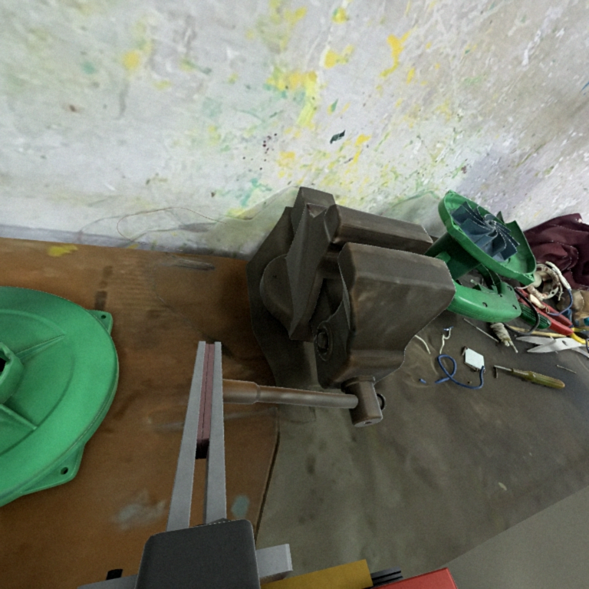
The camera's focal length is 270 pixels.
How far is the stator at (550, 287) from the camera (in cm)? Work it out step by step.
Physical size: about 9.1 cm
Opposite edges: (534, 304), (562, 276)
Apparent size = sqrt((562 - 534)^2 + (304 - 276)^2) = 40 px
Distance from the camera = focal length * physical size / apparent size = 270 * 9.1 / 40 = 61.4 cm
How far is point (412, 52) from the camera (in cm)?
31.3
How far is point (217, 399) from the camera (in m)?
0.127
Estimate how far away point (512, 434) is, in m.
0.358
